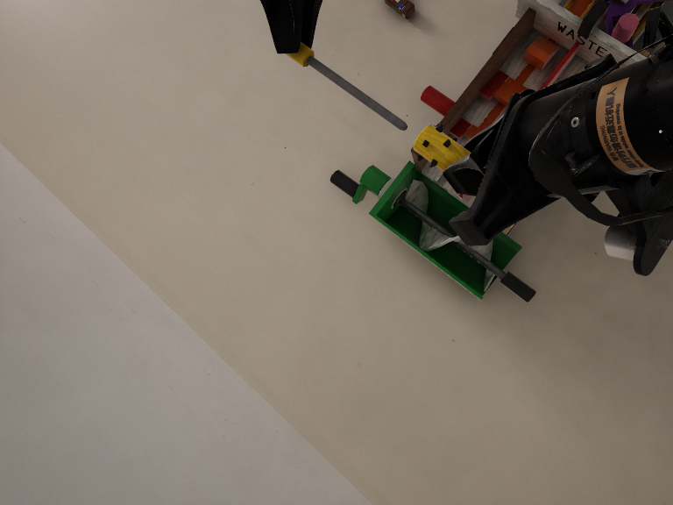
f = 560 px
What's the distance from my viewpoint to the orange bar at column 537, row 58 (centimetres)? 50.1
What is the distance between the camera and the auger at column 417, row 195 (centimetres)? 55.8
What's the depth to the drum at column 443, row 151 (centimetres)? 41.8
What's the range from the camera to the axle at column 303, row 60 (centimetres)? 51.0
